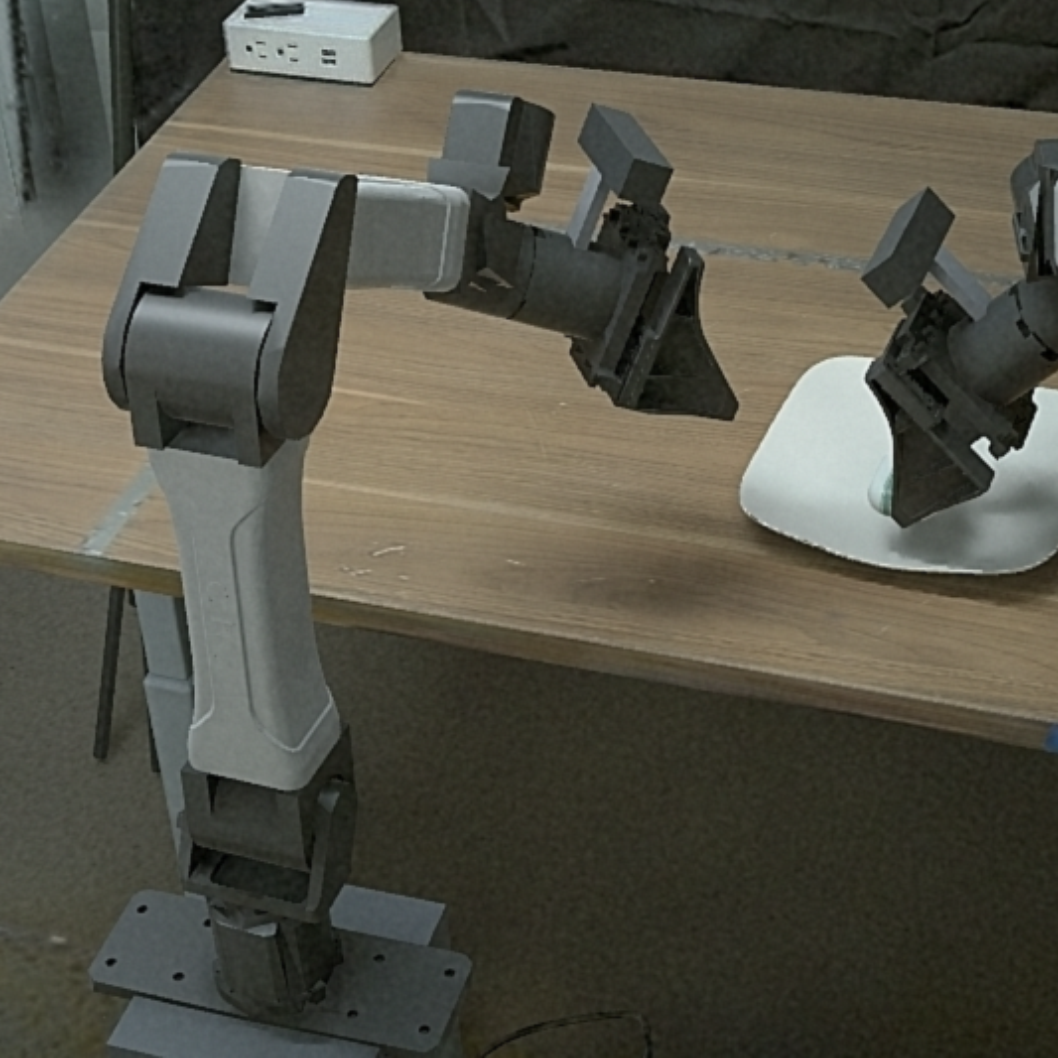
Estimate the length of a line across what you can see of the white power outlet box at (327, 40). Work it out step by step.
Real span ≈ 16.0 cm
Edge pixels: (222, 30), (402, 48)
Apparent span = √((402 - 222)² + (48 - 30)²) = 181 px
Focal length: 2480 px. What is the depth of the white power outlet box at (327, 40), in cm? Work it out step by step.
Distance = focal length × real span / apparent span = 2480 × 16.0 / 181 = 219.2 cm
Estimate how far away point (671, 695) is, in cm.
278.4
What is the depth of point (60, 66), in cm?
323.9
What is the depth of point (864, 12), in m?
2.069
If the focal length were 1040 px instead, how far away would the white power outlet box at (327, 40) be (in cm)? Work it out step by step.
Distance = focal length × real span / apparent span = 1040 × 16.0 / 181 = 91.9 cm
